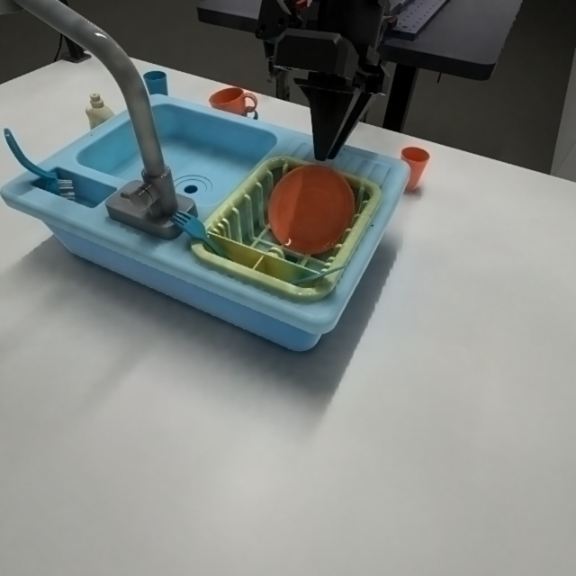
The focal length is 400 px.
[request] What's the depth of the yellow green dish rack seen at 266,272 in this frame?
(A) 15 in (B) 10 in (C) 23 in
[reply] A
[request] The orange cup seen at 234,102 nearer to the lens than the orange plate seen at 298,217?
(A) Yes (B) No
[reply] B
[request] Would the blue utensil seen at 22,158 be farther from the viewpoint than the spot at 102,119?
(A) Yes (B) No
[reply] B
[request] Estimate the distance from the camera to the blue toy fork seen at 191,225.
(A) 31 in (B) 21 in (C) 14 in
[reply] C
